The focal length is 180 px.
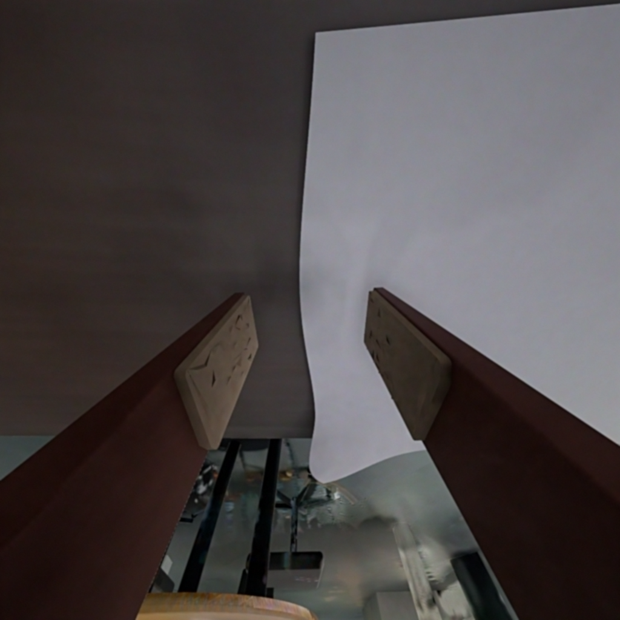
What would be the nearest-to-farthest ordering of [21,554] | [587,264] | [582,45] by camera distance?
[21,554]
[582,45]
[587,264]

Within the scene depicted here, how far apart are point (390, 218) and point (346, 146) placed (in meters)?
0.030

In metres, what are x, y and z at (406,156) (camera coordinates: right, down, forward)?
(0.034, -0.054, 0.065)

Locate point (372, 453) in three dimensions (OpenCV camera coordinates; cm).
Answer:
(4.4, 10.0, 12.8)

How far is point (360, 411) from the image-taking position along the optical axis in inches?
4.61

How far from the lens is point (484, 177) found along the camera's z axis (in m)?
0.068

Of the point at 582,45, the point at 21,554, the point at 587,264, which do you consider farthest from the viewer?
the point at 587,264

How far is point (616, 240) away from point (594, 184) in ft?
0.100

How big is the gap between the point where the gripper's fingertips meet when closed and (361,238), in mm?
40

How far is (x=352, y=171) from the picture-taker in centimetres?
6.6

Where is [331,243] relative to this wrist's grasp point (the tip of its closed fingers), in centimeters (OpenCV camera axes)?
(0.9, -3.1, 0.6)

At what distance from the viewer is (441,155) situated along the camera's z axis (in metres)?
0.065

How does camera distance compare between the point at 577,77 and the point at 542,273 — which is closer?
the point at 577,77

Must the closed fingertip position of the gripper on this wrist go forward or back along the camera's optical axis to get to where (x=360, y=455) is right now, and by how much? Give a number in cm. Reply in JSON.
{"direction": "forward", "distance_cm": 5.4}

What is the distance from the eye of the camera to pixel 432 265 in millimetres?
81

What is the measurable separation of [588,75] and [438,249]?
0.201ft

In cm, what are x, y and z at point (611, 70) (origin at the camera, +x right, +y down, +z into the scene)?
(9.4, -7.5, 5.7)

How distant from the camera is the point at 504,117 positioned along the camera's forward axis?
0.061m

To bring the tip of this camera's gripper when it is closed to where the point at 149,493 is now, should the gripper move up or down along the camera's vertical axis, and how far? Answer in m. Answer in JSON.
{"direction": "down", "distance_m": 0.022}

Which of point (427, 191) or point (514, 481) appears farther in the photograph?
point (427, 191)

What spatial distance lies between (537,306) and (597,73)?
0.273 feet

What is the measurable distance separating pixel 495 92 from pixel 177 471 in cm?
13.0

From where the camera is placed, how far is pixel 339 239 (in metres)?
0.076

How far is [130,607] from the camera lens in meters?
0.022

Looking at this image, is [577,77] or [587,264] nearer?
[577,77]

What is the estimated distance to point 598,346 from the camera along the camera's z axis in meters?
0.102

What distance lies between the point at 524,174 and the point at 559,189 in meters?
0.017
